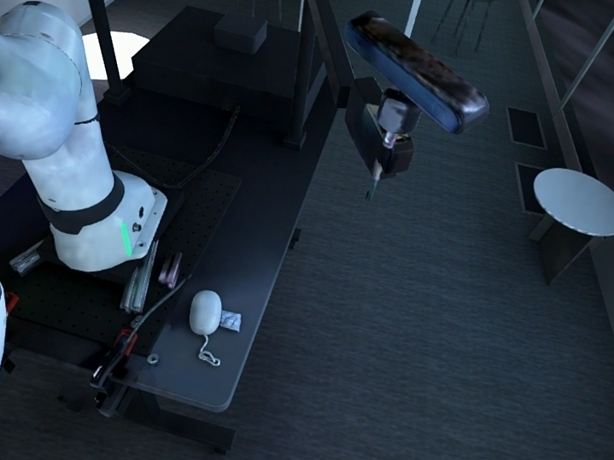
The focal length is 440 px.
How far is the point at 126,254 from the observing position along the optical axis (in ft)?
2.574

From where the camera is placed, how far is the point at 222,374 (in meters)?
0.737

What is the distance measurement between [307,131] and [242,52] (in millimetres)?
300

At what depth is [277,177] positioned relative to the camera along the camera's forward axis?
3.471 ft

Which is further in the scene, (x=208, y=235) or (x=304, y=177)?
(x=304, y=177)

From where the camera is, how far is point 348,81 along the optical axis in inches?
24.03

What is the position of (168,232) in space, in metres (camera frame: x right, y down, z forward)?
(-0.282, 0.005, 0.900)

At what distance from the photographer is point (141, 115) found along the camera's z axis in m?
1.152

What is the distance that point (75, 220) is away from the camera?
68.7 centimetres

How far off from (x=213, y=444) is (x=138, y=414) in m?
0.249

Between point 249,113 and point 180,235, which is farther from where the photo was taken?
point 249,113

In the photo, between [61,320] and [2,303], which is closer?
[2,303]

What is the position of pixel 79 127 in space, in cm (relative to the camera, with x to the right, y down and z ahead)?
(-32.5, -14.7, 63.4)

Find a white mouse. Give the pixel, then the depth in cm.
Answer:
[200, 310], 77.5 cm

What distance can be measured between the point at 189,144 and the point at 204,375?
596 millimetres

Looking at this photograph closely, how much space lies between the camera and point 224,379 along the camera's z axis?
73.2cm

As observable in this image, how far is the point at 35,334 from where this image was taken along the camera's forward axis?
74.5cm

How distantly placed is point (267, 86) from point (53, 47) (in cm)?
66.1
